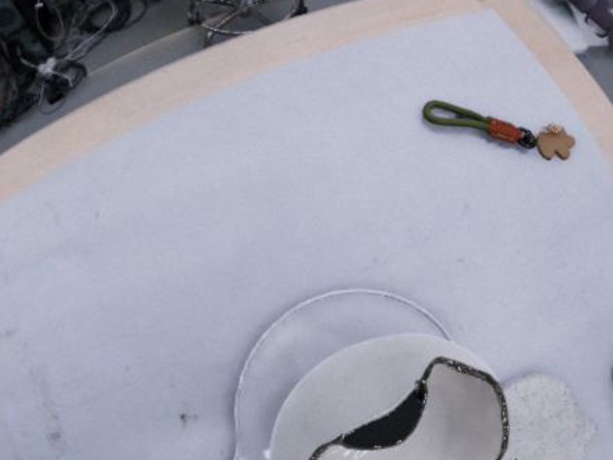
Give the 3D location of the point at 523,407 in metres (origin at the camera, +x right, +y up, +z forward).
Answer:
(0.167, -0.134, 0.243)

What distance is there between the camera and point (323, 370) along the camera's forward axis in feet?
0.64

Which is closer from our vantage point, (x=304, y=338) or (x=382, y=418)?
(x=382, y=418)

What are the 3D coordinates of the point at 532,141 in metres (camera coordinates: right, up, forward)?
(0.217, 0.083, 0.320)

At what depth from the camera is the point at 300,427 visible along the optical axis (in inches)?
6.62

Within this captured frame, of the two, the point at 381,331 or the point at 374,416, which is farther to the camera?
the point at 381,331

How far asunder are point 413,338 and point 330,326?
0.282 feet

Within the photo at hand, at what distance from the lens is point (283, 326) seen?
0.27 meters

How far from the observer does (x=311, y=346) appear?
262 mm

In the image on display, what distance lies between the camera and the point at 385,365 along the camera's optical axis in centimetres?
17.7

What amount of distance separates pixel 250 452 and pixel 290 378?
61mm

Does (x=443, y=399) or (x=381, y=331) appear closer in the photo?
(x=443, y=399)

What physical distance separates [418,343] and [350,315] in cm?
9.0

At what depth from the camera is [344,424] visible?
0.509 ft

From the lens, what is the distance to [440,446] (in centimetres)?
22.9

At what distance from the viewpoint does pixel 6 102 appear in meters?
1.05

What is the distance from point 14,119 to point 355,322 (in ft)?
4.43

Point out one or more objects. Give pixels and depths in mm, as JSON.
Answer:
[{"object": "keychain", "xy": [510, 134], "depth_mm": 325}, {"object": "white eggshell shaped bowl", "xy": [347, 457], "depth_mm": 235}]
